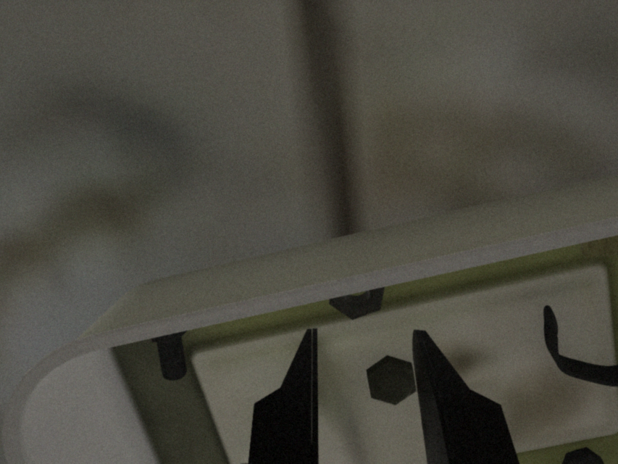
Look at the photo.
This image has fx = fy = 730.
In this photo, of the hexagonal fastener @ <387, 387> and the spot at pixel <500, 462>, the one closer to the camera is the spot at pixel <500, 462>.
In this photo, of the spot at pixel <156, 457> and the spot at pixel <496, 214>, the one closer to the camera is the spot at pixel <496, 214>.
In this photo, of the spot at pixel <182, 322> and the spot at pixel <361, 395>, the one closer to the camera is the spot at pixel <182, 322>.
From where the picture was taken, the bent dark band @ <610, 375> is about 20.2 cm away.
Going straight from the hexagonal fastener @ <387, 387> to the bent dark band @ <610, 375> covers 6.2 cm.
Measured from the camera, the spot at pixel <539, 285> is 19.7 cm away.
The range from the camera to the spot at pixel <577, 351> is 20.6 cm.
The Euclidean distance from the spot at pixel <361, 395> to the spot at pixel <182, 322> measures 8.0 cm.
